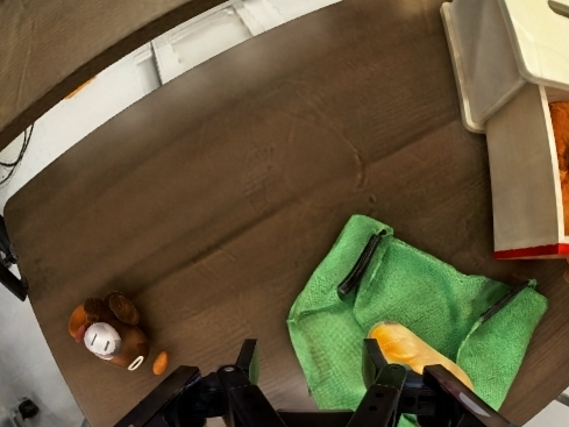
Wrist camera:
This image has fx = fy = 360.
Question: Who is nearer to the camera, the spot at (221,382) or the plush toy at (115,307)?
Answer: Depth-wise, of the spot at (221,382) and the plush toy at (115,307), the nearer is the spot at (221,382).

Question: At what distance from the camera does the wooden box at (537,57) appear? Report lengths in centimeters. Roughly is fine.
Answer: In camera coordinates, the wooden box at (537,57) has a depth of 18 centimeters.

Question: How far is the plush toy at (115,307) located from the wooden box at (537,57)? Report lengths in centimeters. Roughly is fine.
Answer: Measured in 3D, the distance from the plush toy at (115,307) to the wooden box at (537,57) is 34 centimeters.

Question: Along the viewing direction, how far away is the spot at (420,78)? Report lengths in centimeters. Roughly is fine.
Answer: The estimated depth of the spot at (420,78) from the camera is 30 centimeters.

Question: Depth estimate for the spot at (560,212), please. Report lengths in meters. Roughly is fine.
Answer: The range from the camera to the spot at (560,212) is 0.18 meters.

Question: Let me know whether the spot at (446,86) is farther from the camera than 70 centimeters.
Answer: no

